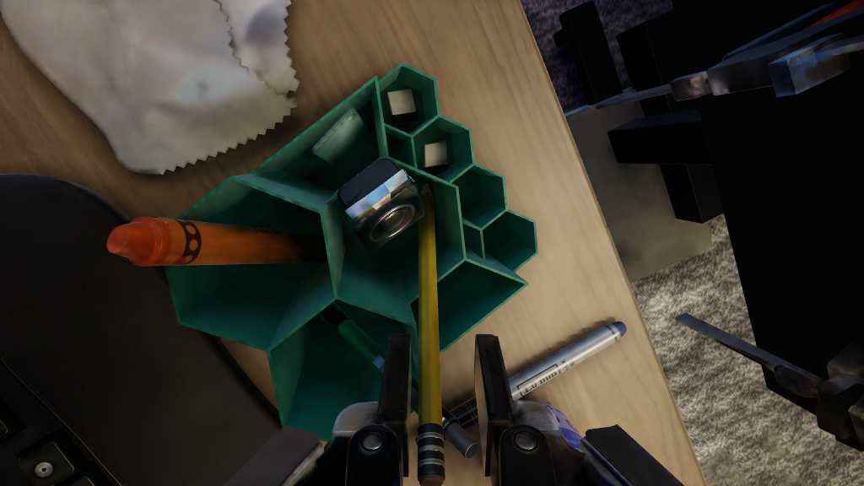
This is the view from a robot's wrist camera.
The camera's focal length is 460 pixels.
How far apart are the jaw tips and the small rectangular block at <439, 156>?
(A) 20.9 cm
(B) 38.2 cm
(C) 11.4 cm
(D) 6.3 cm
C
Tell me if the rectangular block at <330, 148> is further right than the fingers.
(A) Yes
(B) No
B
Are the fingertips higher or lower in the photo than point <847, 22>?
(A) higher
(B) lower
B
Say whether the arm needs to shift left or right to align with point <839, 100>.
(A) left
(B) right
B
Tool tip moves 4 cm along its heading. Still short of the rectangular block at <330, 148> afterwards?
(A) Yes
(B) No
A
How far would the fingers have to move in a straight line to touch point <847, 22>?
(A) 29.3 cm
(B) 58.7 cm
A
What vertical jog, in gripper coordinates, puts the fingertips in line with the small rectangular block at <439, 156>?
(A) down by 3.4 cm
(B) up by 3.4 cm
B
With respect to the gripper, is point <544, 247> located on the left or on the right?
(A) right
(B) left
A
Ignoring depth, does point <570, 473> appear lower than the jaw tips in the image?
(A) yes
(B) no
A
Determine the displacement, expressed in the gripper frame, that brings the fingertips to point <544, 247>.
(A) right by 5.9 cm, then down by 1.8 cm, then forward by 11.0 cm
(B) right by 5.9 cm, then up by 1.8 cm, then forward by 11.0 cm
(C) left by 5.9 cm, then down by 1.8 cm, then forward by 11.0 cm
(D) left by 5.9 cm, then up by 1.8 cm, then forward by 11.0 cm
A
